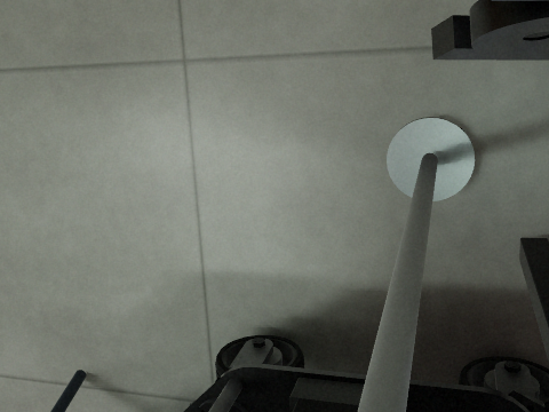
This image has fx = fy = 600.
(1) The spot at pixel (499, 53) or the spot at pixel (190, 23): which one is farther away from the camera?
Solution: the spot at pixel (190, 23)
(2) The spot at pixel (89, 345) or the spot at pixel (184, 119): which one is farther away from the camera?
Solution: the spot at pixel (89, 345)
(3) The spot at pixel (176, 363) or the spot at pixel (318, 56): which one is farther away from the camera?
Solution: the spot at pixel (176, 363)
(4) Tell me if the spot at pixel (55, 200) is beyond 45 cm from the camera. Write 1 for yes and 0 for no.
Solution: 1
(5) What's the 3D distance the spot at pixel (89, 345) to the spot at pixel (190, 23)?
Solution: 62.1 cm
